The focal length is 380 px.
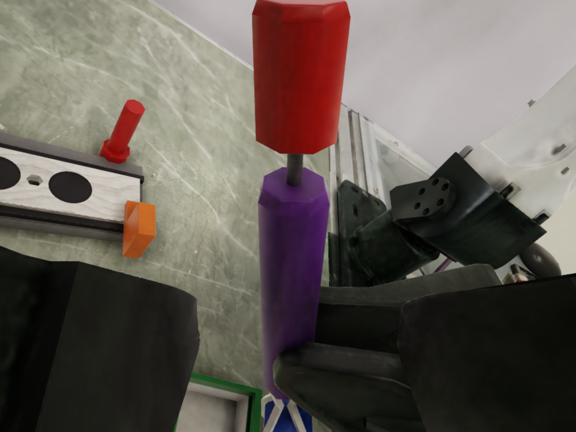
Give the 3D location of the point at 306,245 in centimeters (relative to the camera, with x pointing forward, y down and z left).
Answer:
(7.6, 0.6, -0.4)

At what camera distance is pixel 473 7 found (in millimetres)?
491

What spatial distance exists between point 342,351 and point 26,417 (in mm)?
76

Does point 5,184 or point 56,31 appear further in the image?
point 56,31

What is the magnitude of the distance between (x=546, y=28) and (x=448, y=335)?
0.60 metres

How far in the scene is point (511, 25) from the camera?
50.4 cm

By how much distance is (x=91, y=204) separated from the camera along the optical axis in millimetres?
240

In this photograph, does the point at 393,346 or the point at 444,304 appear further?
the point at 393,346

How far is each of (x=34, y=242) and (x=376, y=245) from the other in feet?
0.87

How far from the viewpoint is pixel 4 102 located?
0.26 meters

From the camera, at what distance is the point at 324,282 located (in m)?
0.35

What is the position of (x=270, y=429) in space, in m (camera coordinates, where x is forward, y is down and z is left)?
(0.129, 0.072, 0.006)

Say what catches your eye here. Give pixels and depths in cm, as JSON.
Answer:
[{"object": "pin", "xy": [130, 124], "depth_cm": 25.2}]

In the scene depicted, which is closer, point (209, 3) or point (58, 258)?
point (58, 258)

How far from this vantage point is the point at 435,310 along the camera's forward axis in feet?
0.23

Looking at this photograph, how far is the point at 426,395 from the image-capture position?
0.250ft

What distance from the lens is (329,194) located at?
437mm

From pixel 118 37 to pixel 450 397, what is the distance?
16.04 inches
